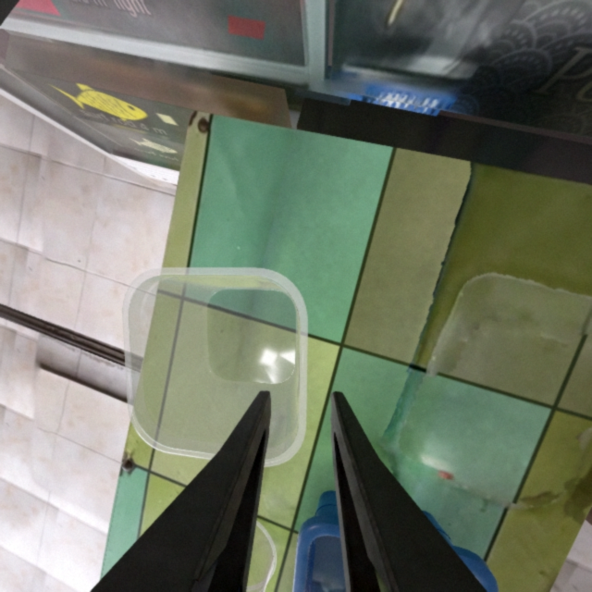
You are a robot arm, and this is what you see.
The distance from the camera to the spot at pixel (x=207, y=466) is 5.4 centimetres.
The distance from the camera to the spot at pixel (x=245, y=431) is 6.7 centimetres.
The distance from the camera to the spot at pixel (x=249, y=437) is 6.5 centimetres.
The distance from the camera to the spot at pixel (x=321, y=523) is 17.0 centimetres.
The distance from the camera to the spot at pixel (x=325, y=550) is 21.9 centimetres.
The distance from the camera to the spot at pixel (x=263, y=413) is 7.7 centimetres.
